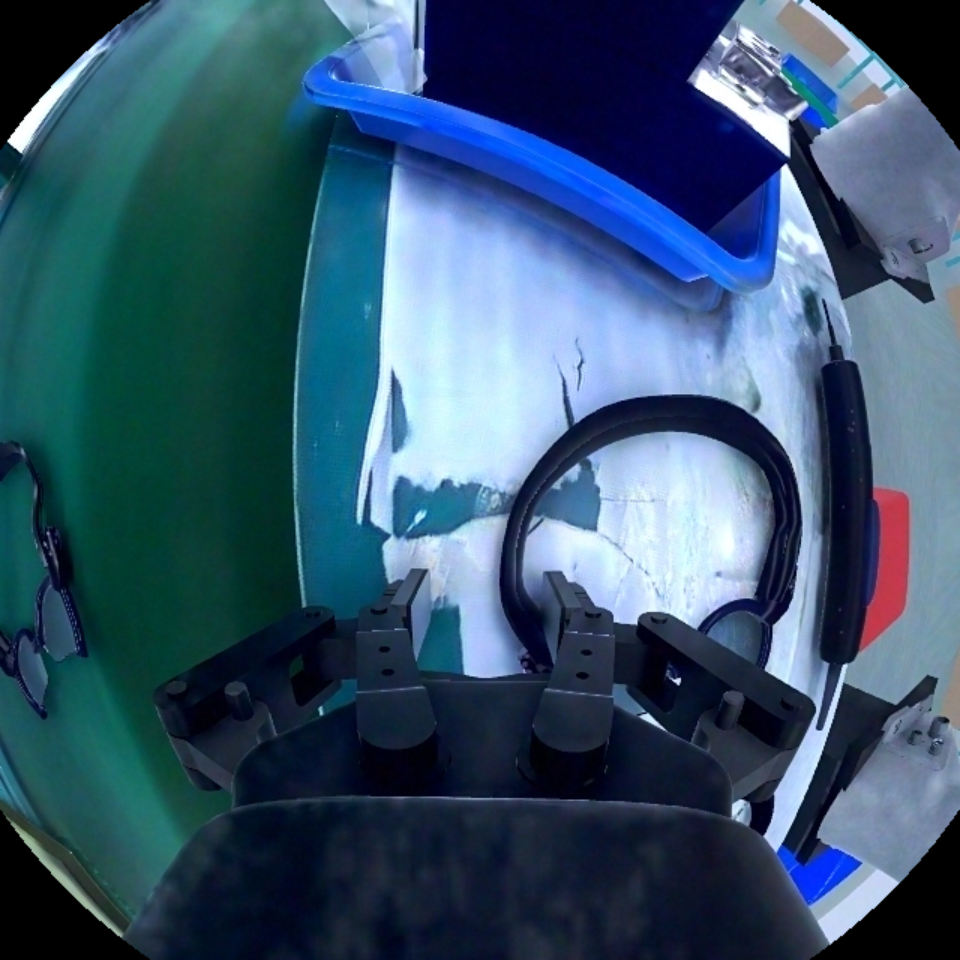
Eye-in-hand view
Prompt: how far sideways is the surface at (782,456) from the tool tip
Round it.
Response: About 15 cm right.

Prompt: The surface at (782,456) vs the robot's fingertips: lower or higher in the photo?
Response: The surface at (782,456) is higher in the photo.

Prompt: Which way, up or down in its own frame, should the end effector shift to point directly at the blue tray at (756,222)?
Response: It's up in the gripper's frame.

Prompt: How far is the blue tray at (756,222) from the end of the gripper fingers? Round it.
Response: Estimated at 21 cm.

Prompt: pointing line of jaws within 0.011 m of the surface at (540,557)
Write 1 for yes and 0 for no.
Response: 0

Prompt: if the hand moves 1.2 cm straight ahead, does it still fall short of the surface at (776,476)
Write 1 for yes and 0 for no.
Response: 1

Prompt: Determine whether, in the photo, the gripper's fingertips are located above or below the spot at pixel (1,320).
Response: In the photo, the gripper's fingertips are below the spot at pixel (1,320).

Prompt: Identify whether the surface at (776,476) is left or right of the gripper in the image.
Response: Right for the surface at (776,476).

